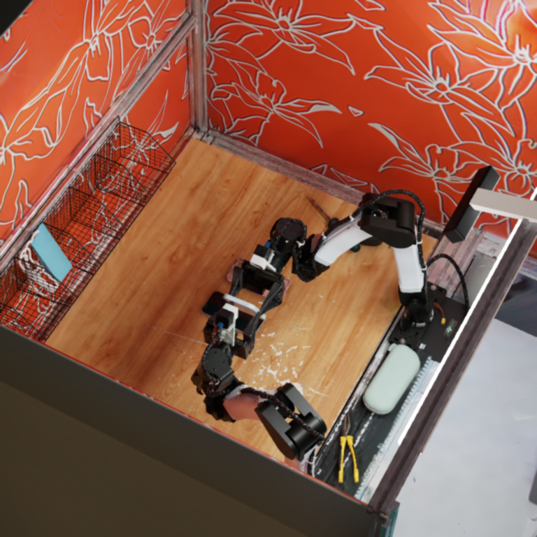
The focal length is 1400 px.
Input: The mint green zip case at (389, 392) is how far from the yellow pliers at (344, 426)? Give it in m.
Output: about 0.13 metres
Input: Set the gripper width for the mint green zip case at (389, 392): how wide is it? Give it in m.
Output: about 0.08 metres
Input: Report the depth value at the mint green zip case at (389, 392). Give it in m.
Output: about 3.24 metres
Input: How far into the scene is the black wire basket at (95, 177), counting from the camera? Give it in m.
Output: about 3.24 metres
